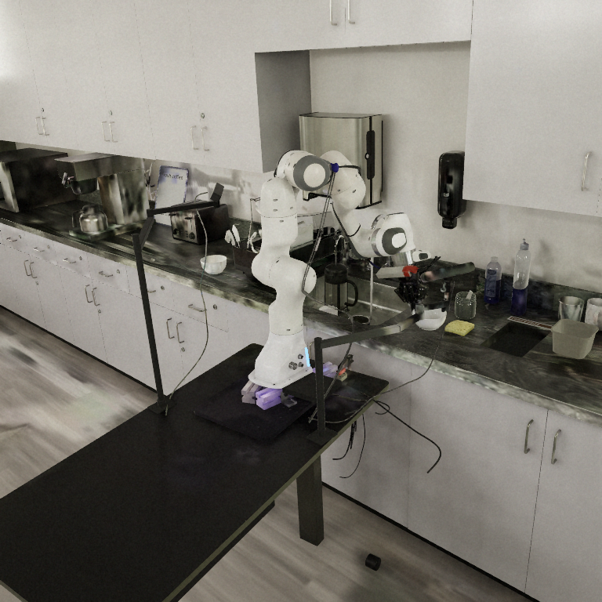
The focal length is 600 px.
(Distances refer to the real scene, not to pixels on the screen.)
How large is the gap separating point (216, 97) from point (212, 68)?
12.1 cm

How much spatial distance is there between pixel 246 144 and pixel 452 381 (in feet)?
4.542

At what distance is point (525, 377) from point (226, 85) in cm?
172.9

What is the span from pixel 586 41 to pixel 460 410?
112.6cm

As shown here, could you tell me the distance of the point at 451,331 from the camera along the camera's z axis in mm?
2097

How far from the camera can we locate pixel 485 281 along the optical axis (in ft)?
7.592

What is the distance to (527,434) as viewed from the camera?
1.756 m

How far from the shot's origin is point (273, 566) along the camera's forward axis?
2286 mm

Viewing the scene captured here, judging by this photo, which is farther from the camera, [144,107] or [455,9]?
[144,107]

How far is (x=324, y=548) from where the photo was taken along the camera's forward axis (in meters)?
2.357

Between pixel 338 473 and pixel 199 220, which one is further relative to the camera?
pixel 199 220

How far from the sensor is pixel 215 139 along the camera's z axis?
108.46 inches

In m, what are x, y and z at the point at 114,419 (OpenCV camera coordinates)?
(-1.022, 0.649, 3.279)

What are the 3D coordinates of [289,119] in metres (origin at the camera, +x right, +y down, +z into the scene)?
(-0.050, -0.805, 2.660)

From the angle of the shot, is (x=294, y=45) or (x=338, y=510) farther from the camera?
(x=338, y=510)

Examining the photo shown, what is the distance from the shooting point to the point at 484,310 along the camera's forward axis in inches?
89.67

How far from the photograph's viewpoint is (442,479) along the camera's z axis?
2.082 m

